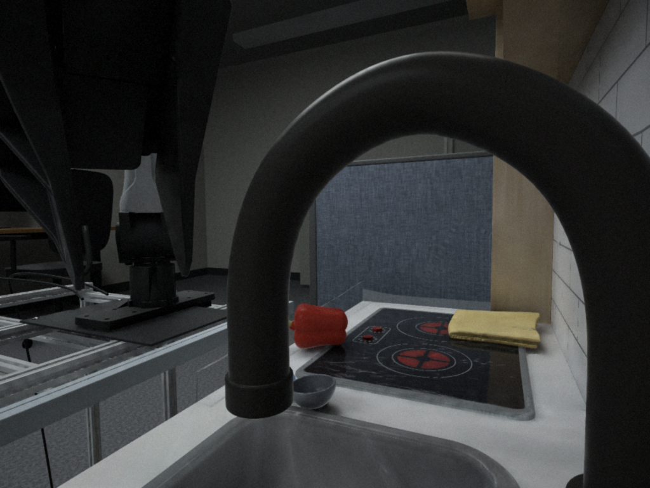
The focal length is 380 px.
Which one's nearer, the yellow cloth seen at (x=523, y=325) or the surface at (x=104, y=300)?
The yellow cloth seen at (x=523, y=325)
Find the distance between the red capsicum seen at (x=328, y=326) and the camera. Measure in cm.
Roughly 40.8cm
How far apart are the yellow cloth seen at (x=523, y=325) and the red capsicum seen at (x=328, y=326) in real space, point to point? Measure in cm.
Roughly 24.1cm
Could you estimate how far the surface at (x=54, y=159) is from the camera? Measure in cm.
Roughly 14.1cm
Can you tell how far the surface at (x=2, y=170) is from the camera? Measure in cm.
Roughly 17.4cm
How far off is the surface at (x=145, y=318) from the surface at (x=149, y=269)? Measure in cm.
Roughly 6.9cm
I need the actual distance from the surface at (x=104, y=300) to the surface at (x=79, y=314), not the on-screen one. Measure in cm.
Roughly 28.9cm
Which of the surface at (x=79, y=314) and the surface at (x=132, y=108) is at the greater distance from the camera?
The surface at (x=79, y=314)
